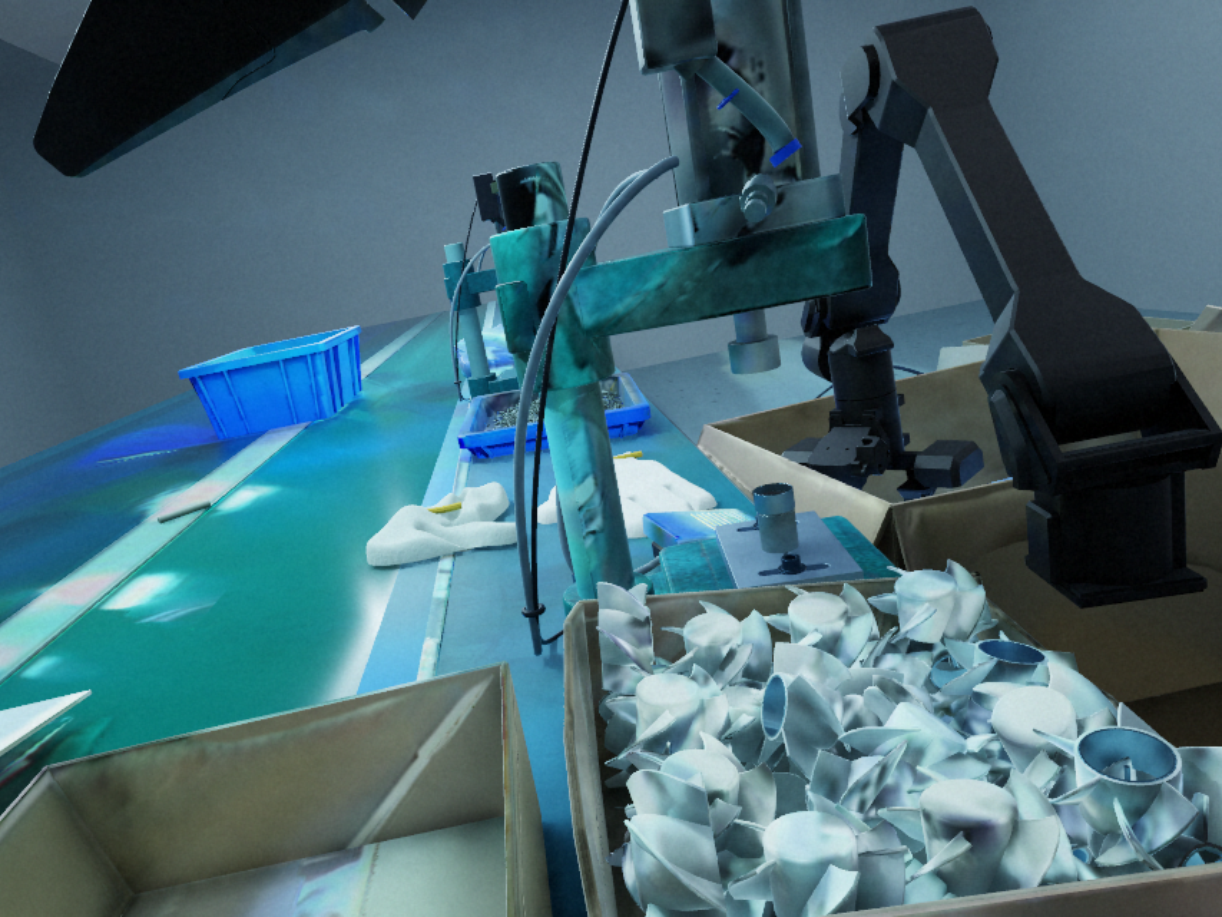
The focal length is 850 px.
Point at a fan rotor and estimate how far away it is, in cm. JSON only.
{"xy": [628, 635], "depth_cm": 33.9}
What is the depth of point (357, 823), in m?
0.36
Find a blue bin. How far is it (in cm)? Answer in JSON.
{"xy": [277, 401], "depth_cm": 164.2}
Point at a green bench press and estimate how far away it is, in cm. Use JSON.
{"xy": [728, 232], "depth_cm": 40.0}
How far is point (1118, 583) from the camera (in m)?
0.45
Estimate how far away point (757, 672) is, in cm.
34.2
